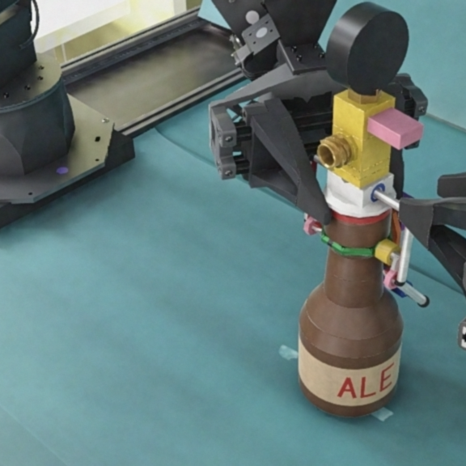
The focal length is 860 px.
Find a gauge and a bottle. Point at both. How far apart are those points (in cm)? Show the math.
Gauge: at (352, 61), depth ≈ 48.0 cm
Bottle: at (349, 331), depth ≈ 59.6 cm
Offset across the image ≈ 16.4 cm
Depth offset = 59.6 − 48.0 = 11.6 cm
Distance = √(offset across the image² + depth offset²) = √(16.4² + 11.6²) = 20.1 cm
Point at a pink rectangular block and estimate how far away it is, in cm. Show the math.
Pixel: (396, 124)
Edge pixels: (373, 115), (417, 140)
Apparent span = √((417 − 373)² + (140 − 115)²) = 51 px
Actual span ≈ 3.0 cm
Distance from the camera = focal length × actual span ÷ apparent span = 860 × 3.0 ÷ 51 = 50.6 cm
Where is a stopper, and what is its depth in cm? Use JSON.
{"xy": [362, 201], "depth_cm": 53.9}
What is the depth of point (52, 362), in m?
0.695
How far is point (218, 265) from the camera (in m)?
0.786
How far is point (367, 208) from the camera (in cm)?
54.3
